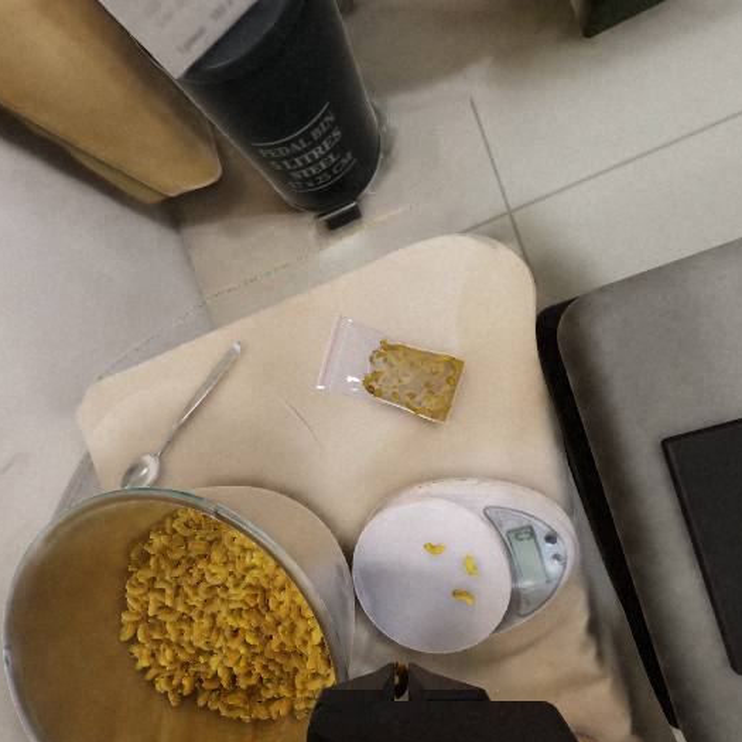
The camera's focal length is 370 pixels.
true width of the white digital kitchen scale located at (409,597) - 156 millimeters
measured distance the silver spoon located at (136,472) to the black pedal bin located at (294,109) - 365 millimeters
